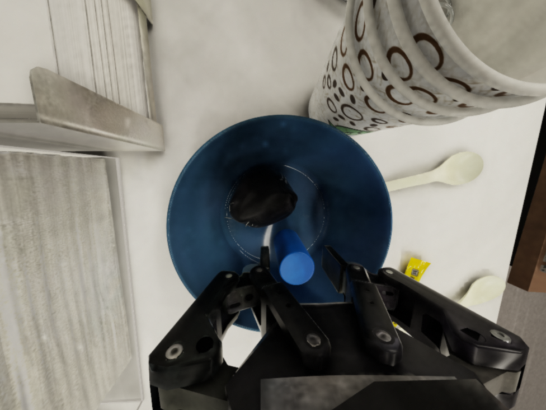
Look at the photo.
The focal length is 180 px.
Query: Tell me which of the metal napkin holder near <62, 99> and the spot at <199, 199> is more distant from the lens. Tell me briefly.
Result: That would be the spot at <199, 199>.
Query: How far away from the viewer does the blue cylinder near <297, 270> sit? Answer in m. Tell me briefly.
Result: It's about 0.150 m away.
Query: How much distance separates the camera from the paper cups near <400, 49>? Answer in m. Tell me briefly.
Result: It's 0.063 m away.
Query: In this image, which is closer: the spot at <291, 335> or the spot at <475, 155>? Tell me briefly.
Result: The spot at <291, 335> is closest.
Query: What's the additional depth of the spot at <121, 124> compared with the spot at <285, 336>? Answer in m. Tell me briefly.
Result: It's 0.051 m farther away.
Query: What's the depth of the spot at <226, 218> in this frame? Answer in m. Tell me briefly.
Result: 0.200 m from the camera.
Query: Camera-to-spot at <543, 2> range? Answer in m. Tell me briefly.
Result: It's roughly 0.077 m from the lens.
